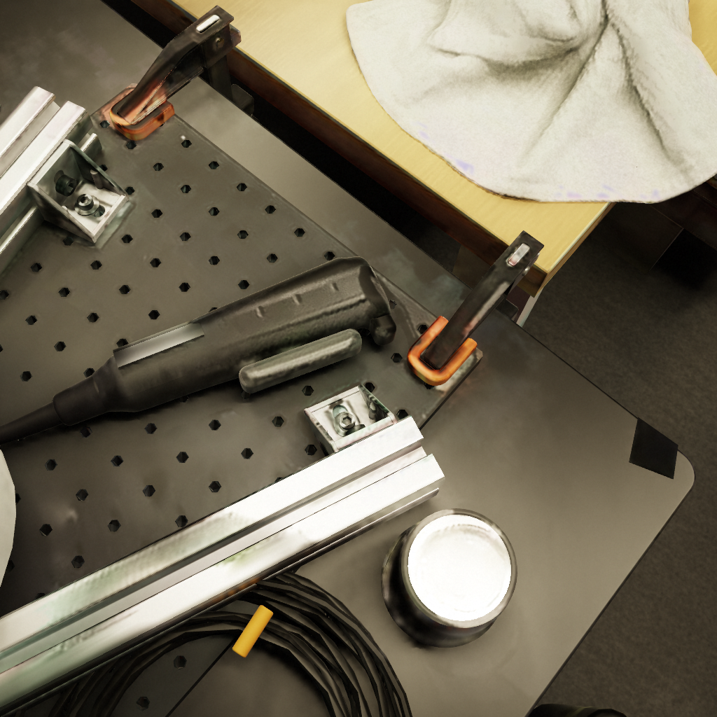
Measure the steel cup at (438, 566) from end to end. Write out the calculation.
Real size ≈ 6.2 cm
Endpoints: (403, 531), (494, 622)
Apparent size = sqrt((494 - 403)^2 + (622 - 531)^2) = 129 px
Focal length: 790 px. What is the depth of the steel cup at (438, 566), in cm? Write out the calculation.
Distance from the camera = focal length * real size / apparent size = 790 * 6.2 / 129 = 38.0 cm
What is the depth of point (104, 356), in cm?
46.5
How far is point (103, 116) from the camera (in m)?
0.532
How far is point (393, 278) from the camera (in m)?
0.510
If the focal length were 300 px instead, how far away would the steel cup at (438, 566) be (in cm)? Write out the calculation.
Distance from the camera = focal length * real size / apparent size = 300 * 6.2 / 129 = 14.4 cm
